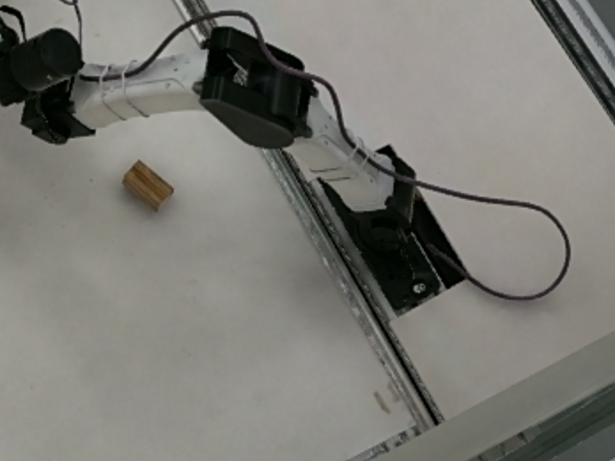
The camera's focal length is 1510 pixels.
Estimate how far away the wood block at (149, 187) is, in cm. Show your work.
Actual size ≈ 6.1 cm
Edge pixels: (129, 170), (166, 201)
Apparent size = √((166 − 129)² + (201 − 170)²) = 48 px
Distance = focal length × actual size / apparent size = 1510 × 6.1 / 48 = 191.9 cm
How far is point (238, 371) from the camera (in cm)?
183.6
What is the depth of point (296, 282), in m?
1.89
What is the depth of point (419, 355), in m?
1.88
